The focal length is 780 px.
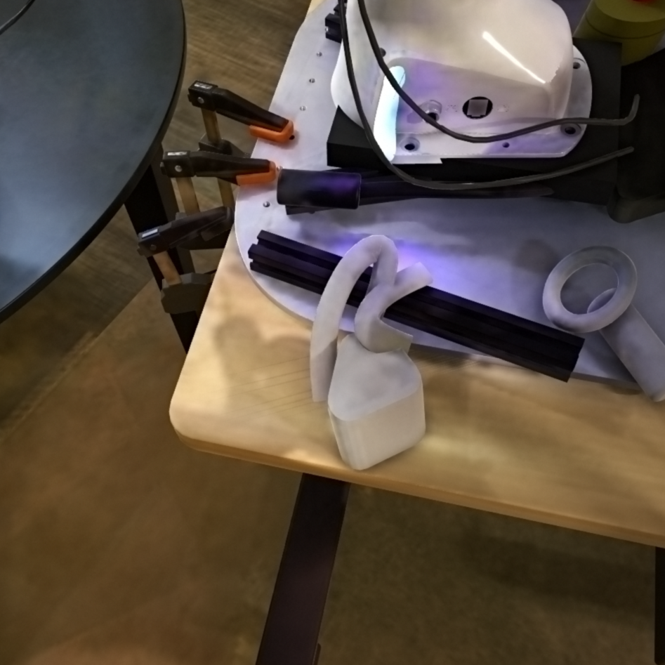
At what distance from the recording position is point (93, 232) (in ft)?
2.626

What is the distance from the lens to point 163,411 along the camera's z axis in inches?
59.95

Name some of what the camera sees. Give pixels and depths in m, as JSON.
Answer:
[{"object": "hand controller", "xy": [632, 348], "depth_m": 0.579}, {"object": "white headset", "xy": [364, 401], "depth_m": 0.525}, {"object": "stop button box", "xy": [640, 17], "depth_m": 0.704}]

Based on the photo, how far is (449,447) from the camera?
581 mm

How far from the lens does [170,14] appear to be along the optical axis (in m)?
0.978

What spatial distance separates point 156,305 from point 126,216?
27.4 centimetres

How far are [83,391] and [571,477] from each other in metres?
1.189

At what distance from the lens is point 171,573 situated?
135.6cm

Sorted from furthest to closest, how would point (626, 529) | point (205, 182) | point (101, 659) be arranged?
point (205, 182) > point (101, 659) > point (626, 529)

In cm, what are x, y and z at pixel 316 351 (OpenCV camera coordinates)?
(-1.2, 1.4, 55.7)

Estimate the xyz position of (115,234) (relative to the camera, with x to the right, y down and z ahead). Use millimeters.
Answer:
(-500, -225, 1766)

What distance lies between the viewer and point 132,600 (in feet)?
4.370

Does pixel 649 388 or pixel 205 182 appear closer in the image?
pixel 649 388

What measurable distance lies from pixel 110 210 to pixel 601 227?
48.5 centimetres

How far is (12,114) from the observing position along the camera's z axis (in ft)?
2.905

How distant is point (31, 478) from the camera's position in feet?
4.755

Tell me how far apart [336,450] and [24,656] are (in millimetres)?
986

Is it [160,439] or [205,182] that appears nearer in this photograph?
[160,439]
